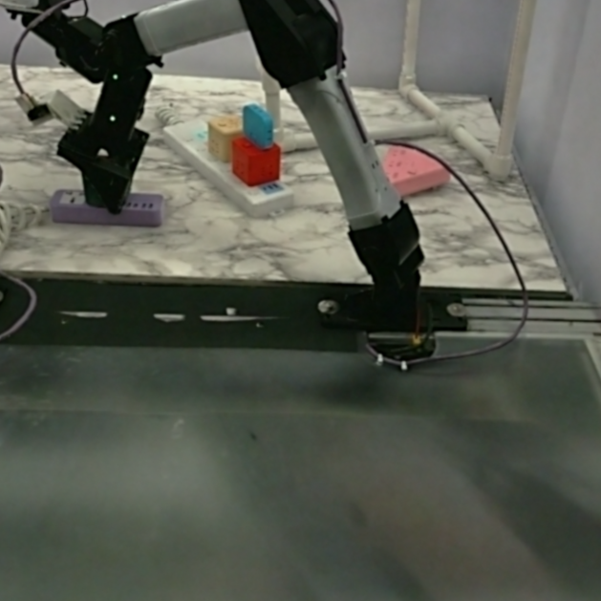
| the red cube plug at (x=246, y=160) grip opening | 8 cm |
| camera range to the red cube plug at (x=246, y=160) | 123 cm |
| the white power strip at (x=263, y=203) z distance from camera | 123 cm |
